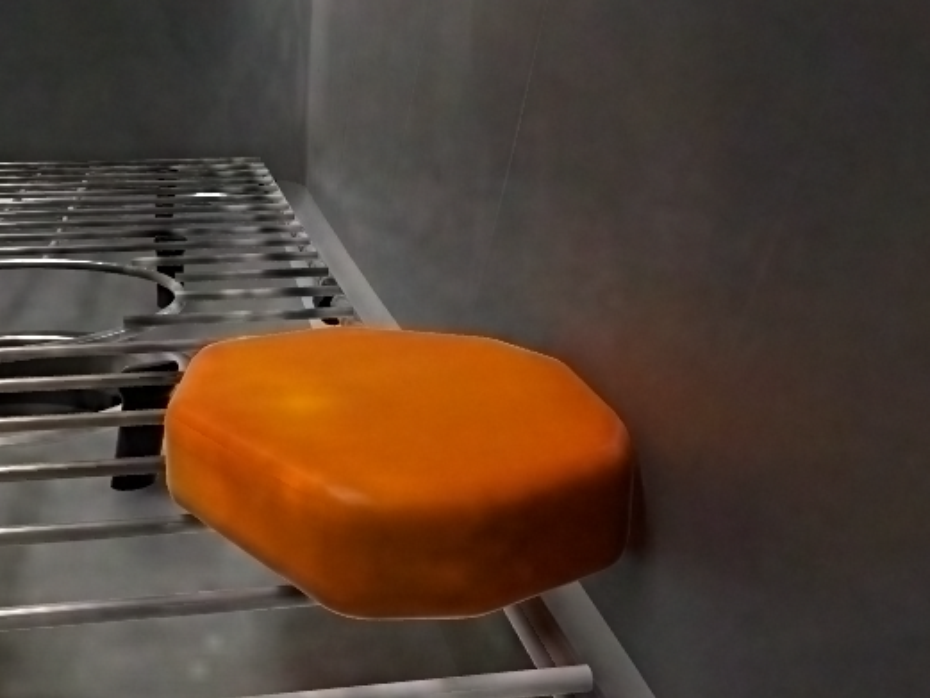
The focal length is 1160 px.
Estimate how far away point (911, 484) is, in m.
0.10
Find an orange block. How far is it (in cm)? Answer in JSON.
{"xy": [395, 506], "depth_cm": 14.3}
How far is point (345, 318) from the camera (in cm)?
32.2
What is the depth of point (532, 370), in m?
0.19
